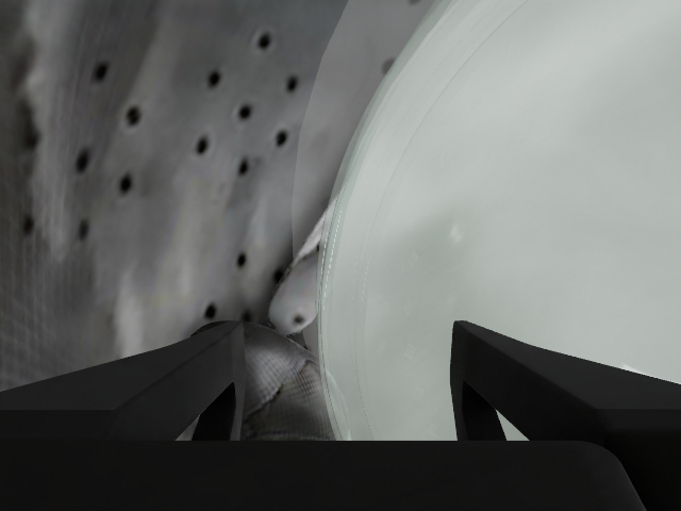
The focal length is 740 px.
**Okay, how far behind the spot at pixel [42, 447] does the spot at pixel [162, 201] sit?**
3.5 in

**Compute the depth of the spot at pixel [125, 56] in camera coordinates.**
5.3 in

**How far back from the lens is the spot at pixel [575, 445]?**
2.8 in

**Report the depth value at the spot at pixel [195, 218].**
6.7 in

